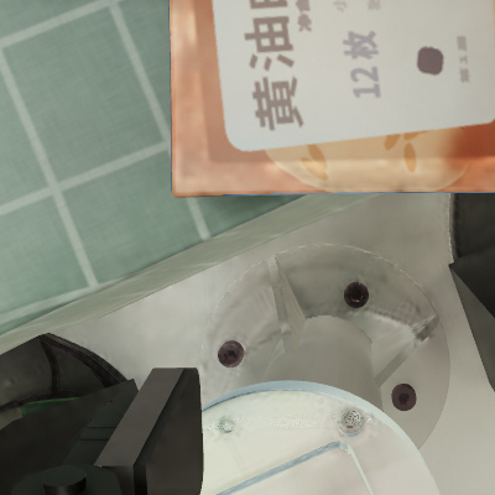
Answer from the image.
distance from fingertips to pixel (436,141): 106 millimetres
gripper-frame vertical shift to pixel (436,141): up: 34 millimetres
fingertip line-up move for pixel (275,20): left: 21 millimetres, then up: 64 millimetres
